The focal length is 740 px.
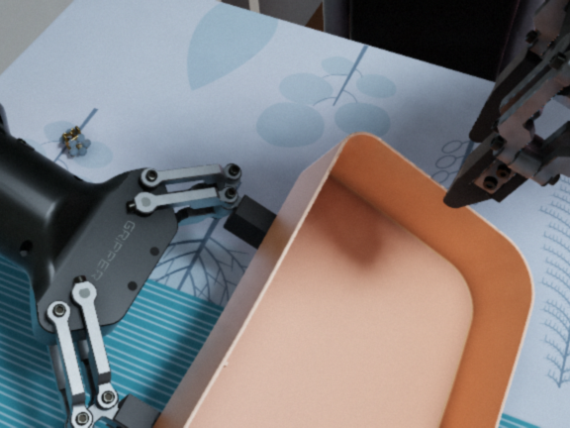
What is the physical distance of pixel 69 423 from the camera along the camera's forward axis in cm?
30.8

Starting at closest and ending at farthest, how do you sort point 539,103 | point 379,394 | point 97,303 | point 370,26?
point 539,103
point 97,303
point 379,394
point 370,26

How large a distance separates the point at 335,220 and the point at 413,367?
8.6 centimetres

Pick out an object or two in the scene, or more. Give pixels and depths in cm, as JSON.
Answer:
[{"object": "flower ornament", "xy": [72, 145], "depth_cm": 49.1}]

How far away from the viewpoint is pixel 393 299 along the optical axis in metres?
0.39

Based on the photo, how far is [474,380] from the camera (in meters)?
0.37

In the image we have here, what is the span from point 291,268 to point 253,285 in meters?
0.05

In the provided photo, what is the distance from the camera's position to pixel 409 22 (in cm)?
69.7

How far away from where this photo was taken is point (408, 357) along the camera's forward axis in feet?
1.26

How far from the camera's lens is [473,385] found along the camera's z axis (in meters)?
0.37

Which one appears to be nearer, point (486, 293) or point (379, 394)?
point (379, 394)

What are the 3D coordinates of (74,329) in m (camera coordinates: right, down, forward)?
(-0.090, 0.049, 0.320)

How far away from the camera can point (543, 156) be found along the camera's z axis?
280 millimetres

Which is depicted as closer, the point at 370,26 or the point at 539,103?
the point at 539,103

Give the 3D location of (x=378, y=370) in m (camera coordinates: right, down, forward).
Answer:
(0.047, 0.079, 0.373)

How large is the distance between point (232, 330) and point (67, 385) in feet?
0.23

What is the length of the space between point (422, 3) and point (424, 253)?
34.1 cm

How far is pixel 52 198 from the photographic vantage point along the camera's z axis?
0.33m
